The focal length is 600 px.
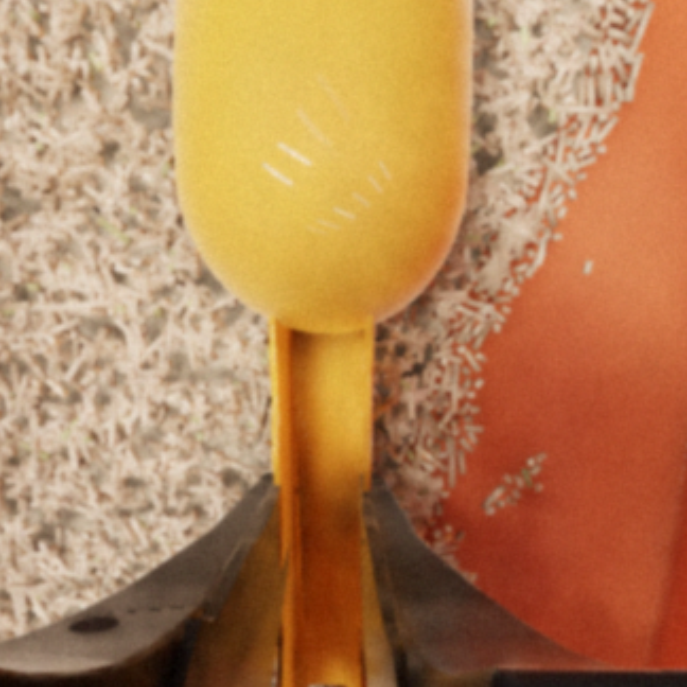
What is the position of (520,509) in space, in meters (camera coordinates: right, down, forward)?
(0.047, 0.045, 0.157)

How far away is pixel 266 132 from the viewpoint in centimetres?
9.3

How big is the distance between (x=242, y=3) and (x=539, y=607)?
0.156 m

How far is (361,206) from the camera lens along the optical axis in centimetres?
9.5

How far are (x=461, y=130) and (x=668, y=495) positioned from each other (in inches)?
4.37

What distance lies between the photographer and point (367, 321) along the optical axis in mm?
120

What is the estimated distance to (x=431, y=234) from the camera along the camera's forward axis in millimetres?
107

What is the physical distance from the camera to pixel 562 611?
0.525ft

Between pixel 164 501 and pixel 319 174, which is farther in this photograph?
pixel 164 501

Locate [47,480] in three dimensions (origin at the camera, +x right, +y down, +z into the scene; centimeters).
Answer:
(-7.1, 3.3, 14.3)

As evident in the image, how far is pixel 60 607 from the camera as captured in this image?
14.9 centimetres

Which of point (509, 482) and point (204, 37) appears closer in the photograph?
point (204, 37)

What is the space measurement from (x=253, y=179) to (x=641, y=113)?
10.0 centimetres

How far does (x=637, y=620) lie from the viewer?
16.0 cm

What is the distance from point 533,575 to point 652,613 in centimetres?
3.5

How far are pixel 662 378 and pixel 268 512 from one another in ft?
0.348

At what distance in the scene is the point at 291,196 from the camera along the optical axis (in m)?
0.094

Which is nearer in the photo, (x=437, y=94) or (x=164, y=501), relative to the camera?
(x=437, y=94)

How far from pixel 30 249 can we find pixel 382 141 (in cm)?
8.5

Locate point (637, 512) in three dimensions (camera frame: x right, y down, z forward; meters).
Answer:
(0.078, 0.045, 0.156)

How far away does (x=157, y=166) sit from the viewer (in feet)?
0.442
